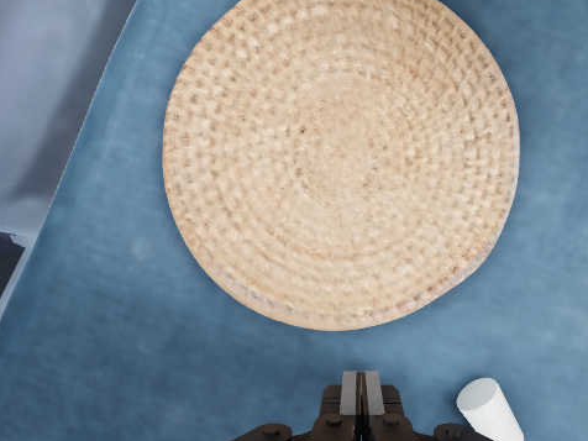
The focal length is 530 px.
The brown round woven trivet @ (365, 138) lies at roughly 23 centimetres from the camera.
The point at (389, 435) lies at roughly 16 centimetres from the camera.
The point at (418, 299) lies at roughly 23 centimetres from the camera.
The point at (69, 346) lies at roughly 25 centimetres from the camera.
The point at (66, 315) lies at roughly 25 centimetres from the camera.
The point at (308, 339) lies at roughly 24 centimetres from the camera.
